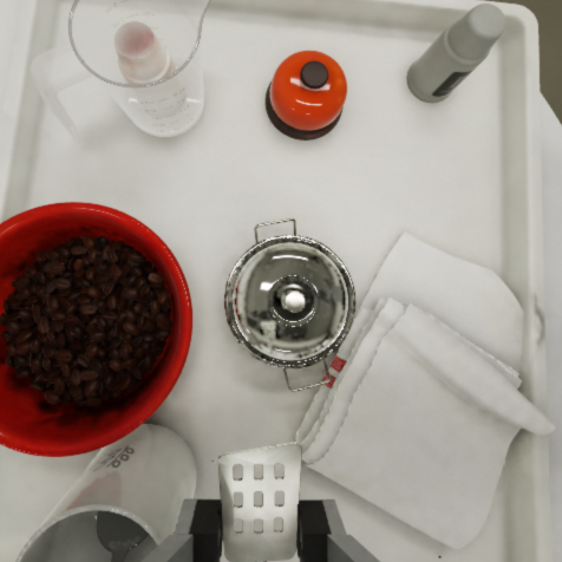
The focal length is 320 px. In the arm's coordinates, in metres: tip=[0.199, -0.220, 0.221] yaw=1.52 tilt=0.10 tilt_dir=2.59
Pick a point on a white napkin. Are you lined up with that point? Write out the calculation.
White napkin: at (407, 379)
Where the gripper would land: (247, 389)
Offset right in the image ≈ 0.121 m
Offset up in the image ≈ 0.014 m
Image right, in the arm's axes = (cos(yaw), sin(yaw)) = (cos(1.52), sin(1.52)) = (0.051, 0.999)
Image up, in the arm's axes = (-sin(yaw), cos(yaw)) = (-0.999, 0.051)
Move = offset right × image right + offset up × image up = 0.121 × (0.051, 0.999) + 0.014 × (-0.999, 0.051) = (-0.008, 0.122) m
Goal = tip + move = (0.199, -0.220) + (-0.008, 0.122) = (0.191, -0.098) m
Distance to move = √((-0.008)² + 0.122²) = 0.122 m
Lined up (within 0.02 m)? 0.122 ≥ 0.02, so no
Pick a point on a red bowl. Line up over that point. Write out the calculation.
Red bowl: at (32, 425)
Where the gripper would land: (247, 389)
Offset right in the image ≈ -0.143 m
Offset up in the image ≈ -0.006 m
Image right, in the arm's axes = (cos(yaw), sin(yaw)) = (cos(1.52), sin(1.52)) = (0.051, 0.999)
Image up, in the arm's axes = (-sin(yaw), cos(yaw)) = (-0.999, 0.051)
Move = offset right × image right + offset up × image up = -0.143 × (0.051, 0.999) + (-0.006) × (-0.999, 0.051) = (-0.001, -0.143) m
Goal = tip + move = (0.199, -0.220) + (-0.001, -0.143) = (0.198, -0.363) m
Distance to move = √((-0.001)² + (-0.143)²) = 0.143 m
Lined up already (within 0.02 m)? 0.143 ≥ 0.02, so no
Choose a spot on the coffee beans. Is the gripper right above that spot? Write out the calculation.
Coffee beans: at (132, 368)
Where the gripper would land: (247, 389)
Offset right in the image ≈ -0.084 m
Offset up in the image ≈ 0.025 m
Image right, in the arm's axes = (cos(yaw), sin(yaw)) = (cos(1.52), sin(1.52)) = (0.051, 0.999)
Image up, in the arm's axes = (-sin(yaw), cos(yaw)) = (-0.999, 0.051)
Move = offset right × image right + offset up × image up = -0.084 × (0.051, 0.999) + 0.025 × (-0.999, 0.051) = (-0.029, -0.083) m
Goal = tip + move = (0.199, -0.220) + (-0.029, -0.083) = (0.170, -0.303) m
Distance to move = √((-0.029)² + (-0.083)²) = 0.088 m
Lined up (within 0.02 m)? 0.088 ≥ 0.02, so no
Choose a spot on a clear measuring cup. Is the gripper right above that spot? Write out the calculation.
Clear measuring cup: at (180, 26)
Where the gripper would land: (247, 389)
Offset right in the image ≈ -0.053 m
Offset up in the image ≈ 0.278 m
Image right, in the arm's axes = (cos(yaw), sin(yaw)) = (cos(1.52), sin(1.52)) = (0.051, 0.999)
Image up, in the arm's axes = (-sin(yaw), cos(yaw)) = (-0.999, 0.051)
Move = offset right × image right + offset up × image up = -0.053 × (0.051, 0.999) + 0.278 × (-0.999, 0.051) = (-0.280, -0.039) m
Goal = tip + move = (0.199, -0.220) + (-0.280, -0.039) = (-0.081, -0.259) m
Distance to move = √((-0.280)² + (-0.039)²) = 0.283 m
Lined up (within 0.02 m)? 0.283 ≥ 0.02, so no
